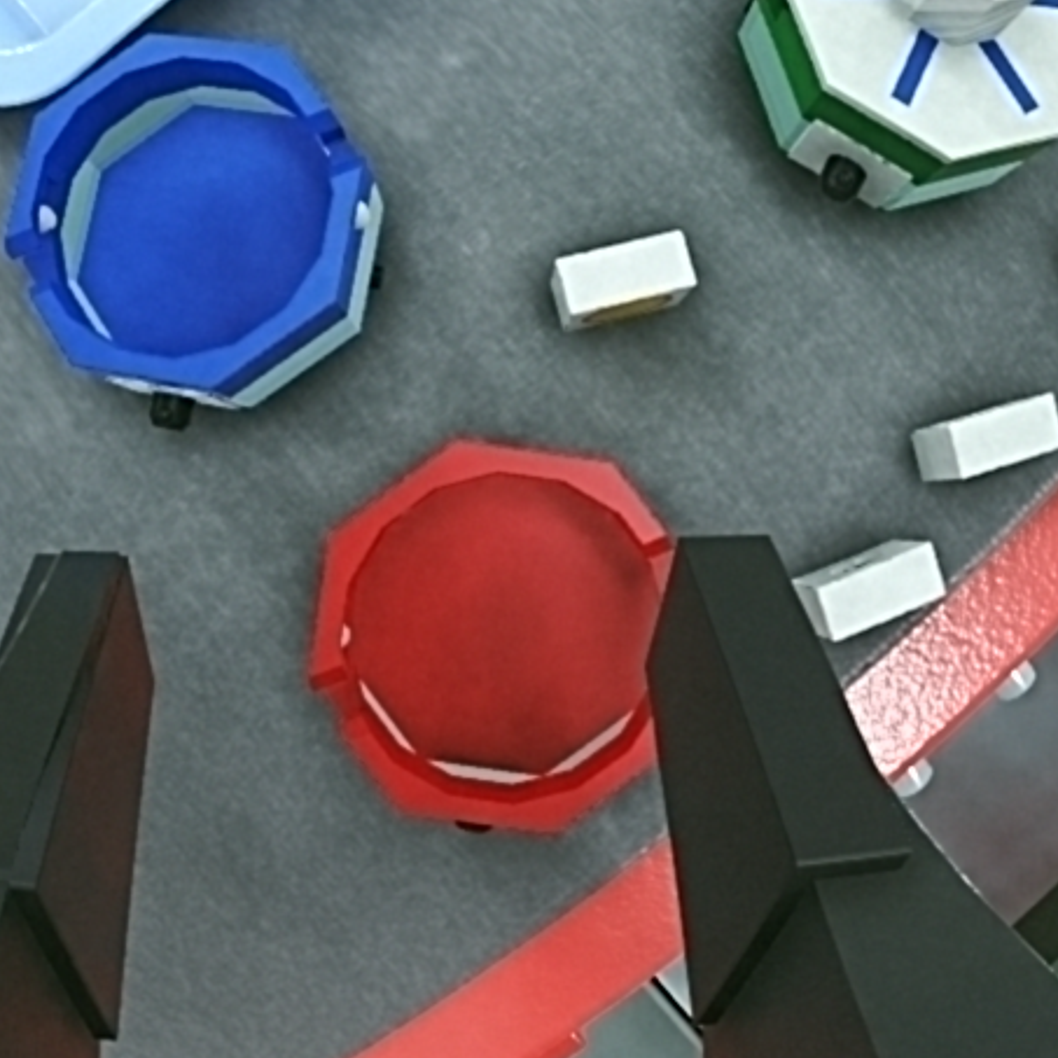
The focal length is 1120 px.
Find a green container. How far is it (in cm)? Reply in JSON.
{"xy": [839, 145], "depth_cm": 23.6}
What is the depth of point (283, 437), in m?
0.280
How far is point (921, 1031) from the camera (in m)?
0.062
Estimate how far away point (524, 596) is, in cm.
25.6
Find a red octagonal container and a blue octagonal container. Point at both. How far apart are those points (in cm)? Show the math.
Red octagonal container: at (468, 666), depth: about 25.6 cm
Blue octagonal container: at (178, 195), depth: about 27.3 cm
Offset in the image plane: about 13.4 cm
Depth offset = 27.3 - 25.6 = 1.7 cm
Distance = sqrt(offset in the image plane^2 + depth offset^2) = sqrt(13.4^2 + 1.7^2) = 13.5 cm
